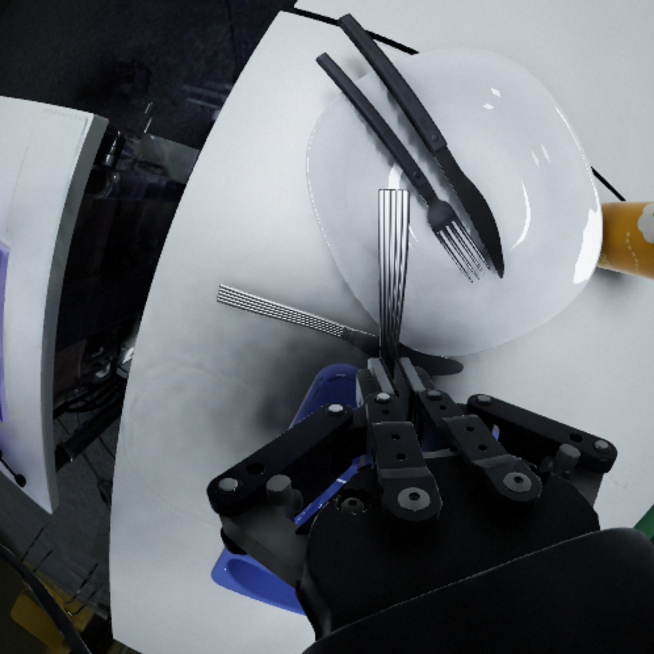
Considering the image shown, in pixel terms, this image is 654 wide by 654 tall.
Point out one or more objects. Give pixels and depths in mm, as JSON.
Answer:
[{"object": "ribbed knife", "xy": [373, 346], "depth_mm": 269}, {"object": "ribbed fork", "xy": [395, 227], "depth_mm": 144}]

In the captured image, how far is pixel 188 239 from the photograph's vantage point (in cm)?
26.1

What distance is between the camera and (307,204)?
0.808 feet

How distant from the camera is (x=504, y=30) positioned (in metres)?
0.19

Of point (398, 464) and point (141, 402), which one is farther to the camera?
point (141, 402)

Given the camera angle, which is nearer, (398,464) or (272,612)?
(398,464)

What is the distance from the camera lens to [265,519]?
75 mm

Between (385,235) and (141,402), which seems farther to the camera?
(141,402)

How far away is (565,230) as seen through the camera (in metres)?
0.21

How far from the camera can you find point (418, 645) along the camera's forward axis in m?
0.03

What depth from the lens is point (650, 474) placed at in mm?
292

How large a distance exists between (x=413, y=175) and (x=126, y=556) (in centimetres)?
65.0

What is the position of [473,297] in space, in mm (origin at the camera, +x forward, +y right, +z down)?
(240, 110, -22)

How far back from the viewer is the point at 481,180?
226 millimetres

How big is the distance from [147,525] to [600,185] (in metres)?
0.65

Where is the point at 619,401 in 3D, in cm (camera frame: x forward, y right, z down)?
(26.8, 31.6, 8.0)

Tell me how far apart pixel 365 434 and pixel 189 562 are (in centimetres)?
45.9

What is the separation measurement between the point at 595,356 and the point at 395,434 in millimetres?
291
